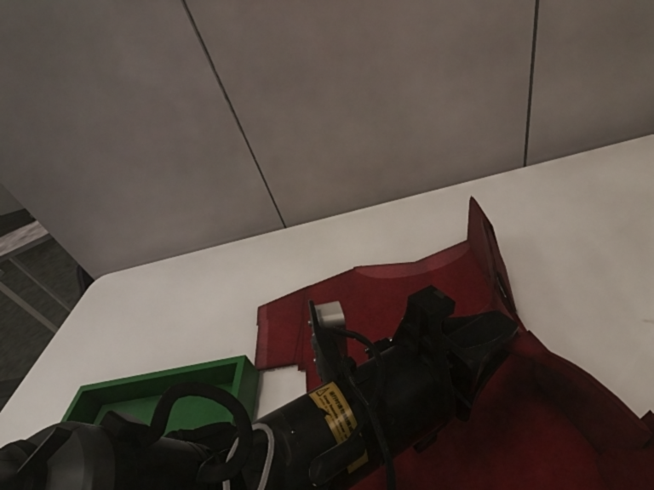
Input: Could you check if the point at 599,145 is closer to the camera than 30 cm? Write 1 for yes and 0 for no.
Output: 0
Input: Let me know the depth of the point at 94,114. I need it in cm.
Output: 50.5
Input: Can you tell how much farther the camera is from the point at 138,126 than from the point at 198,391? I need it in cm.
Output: 34.4
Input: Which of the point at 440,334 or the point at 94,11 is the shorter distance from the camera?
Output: point at 440,334
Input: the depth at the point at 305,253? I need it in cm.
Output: 55.5
